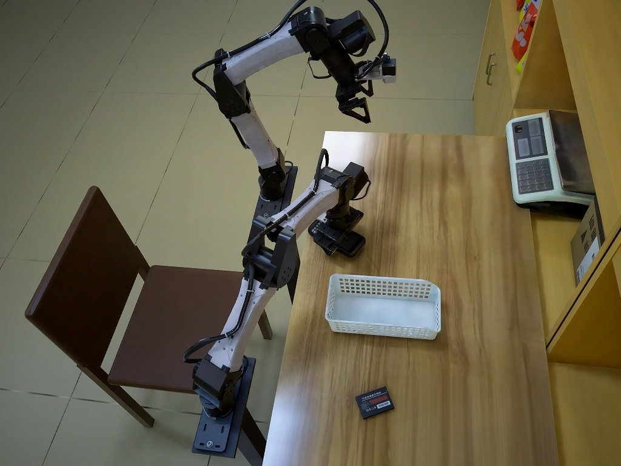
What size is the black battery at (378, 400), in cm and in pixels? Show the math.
Physical size ≈ 7.1 cm
Edge pixels: (359, 408), (389, 397)
Size in pixels = √((389 - 359)² + (408 - 397)²) = 32 px
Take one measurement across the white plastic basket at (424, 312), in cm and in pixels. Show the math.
Physical size ≈ 13.8 cm
Edge pixels: (381, 335), (386, 277)
Size in pixels = √((386 - 381)² + (335 - 277)²) = 58 px
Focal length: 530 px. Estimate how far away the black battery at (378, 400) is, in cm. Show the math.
Distance = focal length · physical size / size in pixels = 530 · 7.1 / 32 = 117.6 cm
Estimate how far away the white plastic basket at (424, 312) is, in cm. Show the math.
Distance = focal length · physical size / size in pixels = 530 · 13.8 / 58 = 126.1 cm
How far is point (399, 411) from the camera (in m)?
1.147
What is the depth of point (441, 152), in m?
1.591
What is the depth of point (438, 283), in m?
1.326
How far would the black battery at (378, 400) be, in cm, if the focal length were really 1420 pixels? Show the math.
Distance = focal length · physical size / size in pixels = 1420 · 7.1 / 32 = 315.1 cm
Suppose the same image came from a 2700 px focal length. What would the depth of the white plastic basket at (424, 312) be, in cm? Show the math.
Distance = focal length · physical size / size in pixels = 2700 · 13.8 / 58 = 642.4 cm
